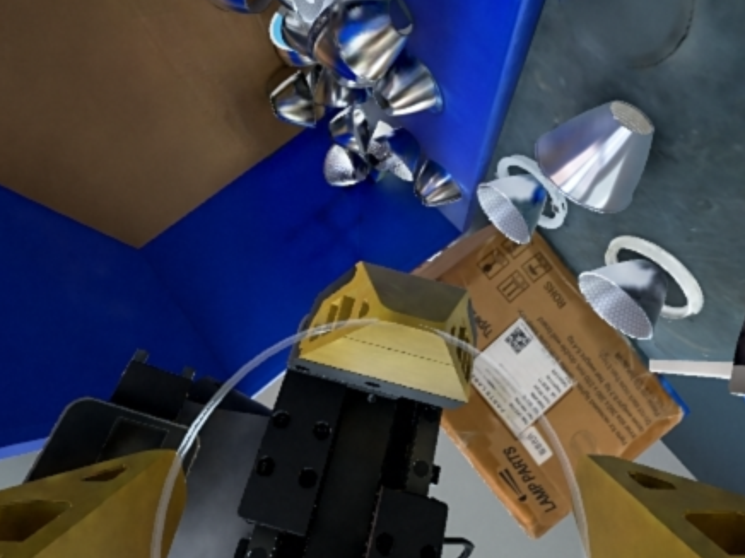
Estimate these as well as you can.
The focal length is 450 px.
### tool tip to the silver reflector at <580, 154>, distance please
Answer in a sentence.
Measured from the fingertips, the silver reflector at <580, 154> is 25.5 centimetres away.

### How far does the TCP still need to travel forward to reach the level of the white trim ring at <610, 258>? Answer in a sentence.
The remaining forward travel before the fingers are even with the white trim ring at <610, 258> is 33.2 centimetres.

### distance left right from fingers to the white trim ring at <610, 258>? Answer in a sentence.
To line the gripper up with the white trim ring at <610, 258>, it needs to move 21.1 centimetres to the right.

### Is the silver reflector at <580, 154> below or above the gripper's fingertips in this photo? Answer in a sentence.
In the photo, the silver reflector at <580, 154> is above the gripper's fingertips.

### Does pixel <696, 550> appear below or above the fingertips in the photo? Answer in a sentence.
In the photo, pixel <696, 550> is below the fingertips.

